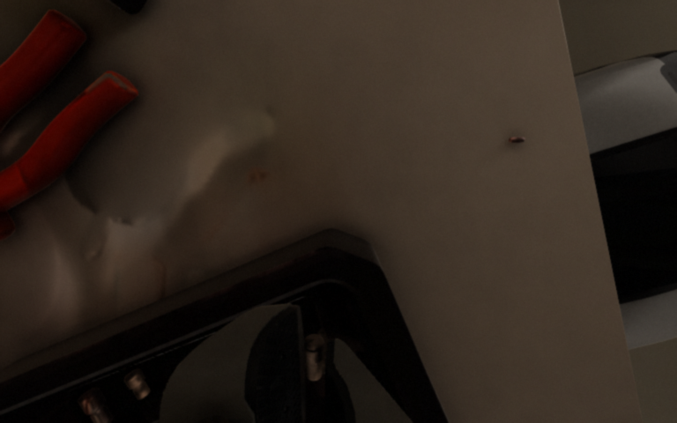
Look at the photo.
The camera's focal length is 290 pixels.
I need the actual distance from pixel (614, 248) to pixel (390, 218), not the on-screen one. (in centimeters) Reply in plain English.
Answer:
Straight-line distance, pixel (614, 248) to pixel (390, 218): 67.9 centimeters.
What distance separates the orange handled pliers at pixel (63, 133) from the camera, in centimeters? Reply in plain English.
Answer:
The depth of the orange handled pliers at pixel (63, 133) is 14.8 centimeters.
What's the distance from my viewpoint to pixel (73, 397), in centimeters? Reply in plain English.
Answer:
The z-distance from the camera to pixel (73, 397) is 15.1 centimeters.
